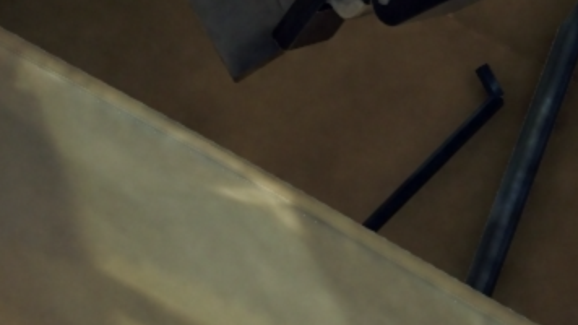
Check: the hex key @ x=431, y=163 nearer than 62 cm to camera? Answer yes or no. No.
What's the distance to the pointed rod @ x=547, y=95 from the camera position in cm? Around 80.3 cm.
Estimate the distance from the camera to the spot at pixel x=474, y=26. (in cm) Around 82.9 cm.
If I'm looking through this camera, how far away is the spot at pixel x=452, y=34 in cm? Around 82.3 cm.
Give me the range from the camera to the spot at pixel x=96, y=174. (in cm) Around 59.3 cm.
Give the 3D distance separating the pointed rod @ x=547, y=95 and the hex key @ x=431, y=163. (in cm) Around 4.5 cm.
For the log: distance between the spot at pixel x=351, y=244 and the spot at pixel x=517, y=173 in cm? Around 26.8 cm.
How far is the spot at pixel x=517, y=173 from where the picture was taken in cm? Around 79.3 cm.
